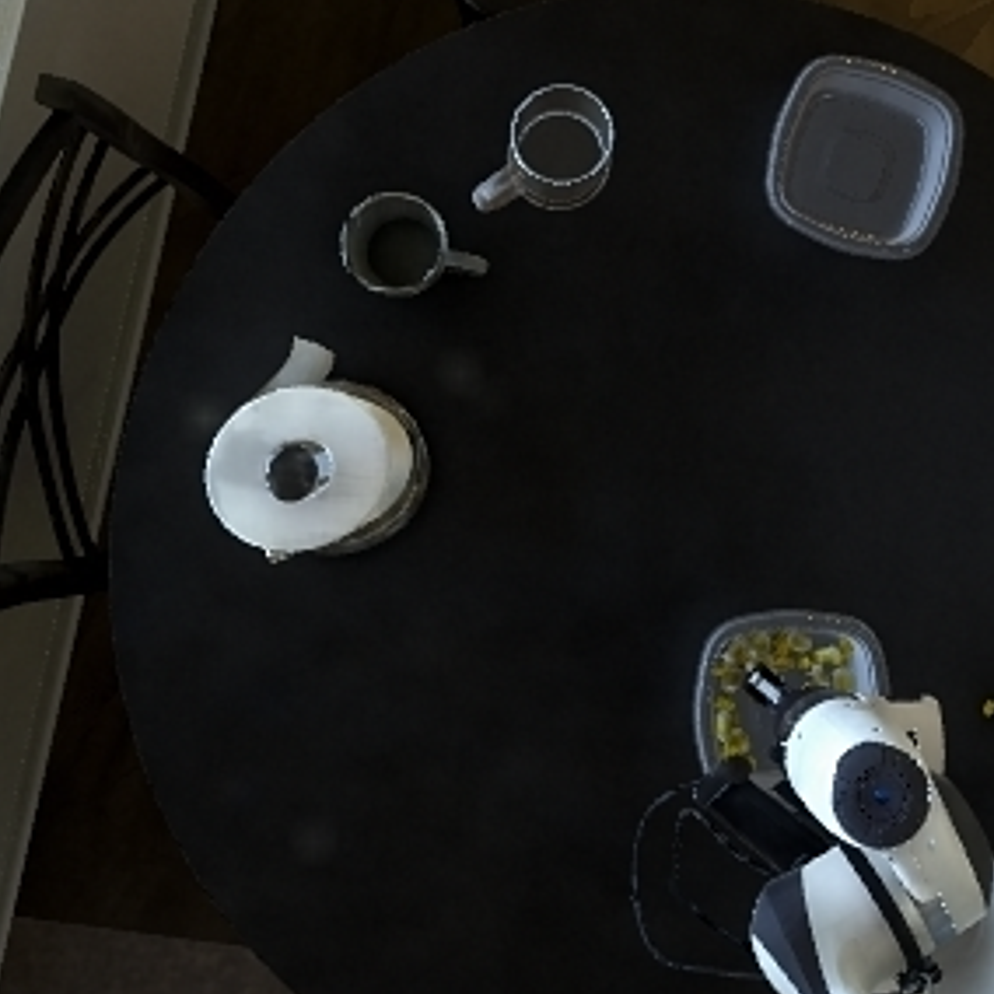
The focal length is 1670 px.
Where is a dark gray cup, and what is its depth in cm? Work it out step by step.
Position in the image: (383, 225)
Edges: (357, 207), (433, 283)
Apparent size = sqrt((433 - 357)**2 + (283 - 207)**2) = 107 px
True size ~ 9.4 cm
Distance from the camera = focal length * true size / apparent size = 1670 * 9.4 / 107 = 146.7 cm
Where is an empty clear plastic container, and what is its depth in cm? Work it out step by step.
Position in the image: (880, 187)
Edges: (834, 248), (895, 67)
Apparent size = sqrt((895 - 834)**2 + (248 - 67)**2) = 191 px
True size ~ 17.9 cm
Distance from the camera = focal length * true size / apparent size = 1670 * 17.9 / 191 = 156.5 cm
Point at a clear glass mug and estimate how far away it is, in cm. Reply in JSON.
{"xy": [558, 169], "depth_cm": 154.6}
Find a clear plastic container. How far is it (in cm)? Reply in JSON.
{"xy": [771, 621], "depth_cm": 149.3}
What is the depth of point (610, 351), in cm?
155.4
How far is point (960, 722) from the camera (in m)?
1.56
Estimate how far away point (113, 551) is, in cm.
148.2
